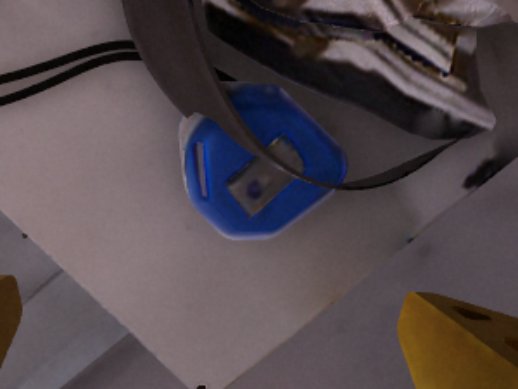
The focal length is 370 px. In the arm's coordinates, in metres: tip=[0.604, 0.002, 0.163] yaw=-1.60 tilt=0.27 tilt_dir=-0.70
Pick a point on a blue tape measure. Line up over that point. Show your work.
Blue tape measure: pixel (261, 192)
Going straight down, the gripper lands at: (178, 189)
Offset right in the image ~ 0.030 m
Offset up in the image ~ 0.009 m
Image right, in the arm's axes = (cos(yaw), sin(yaw)) = (cos(-1.60), sin(-1.60)) = (-0.029, -1.000)
Image up, in the arm's axes = (-sin(yaw), cos(yaw)) = (1.000, -0.029)
Move = offset right * image right + offset up * image up = 0.030 * (-0.029, -1.000) + 0.009 * (1.000, -0.029) = (0.008, -0.030) m
Target = tip + move = (0.604, 0.002) + (0.008, -0.030) = (0.612, -0.028) m
Length of the move = sqrt(0.008**2 + (-0.030)**2) = 0.031 m
Lined up before moving (within 0.02 m)? 0.031 >= 0.02, so no
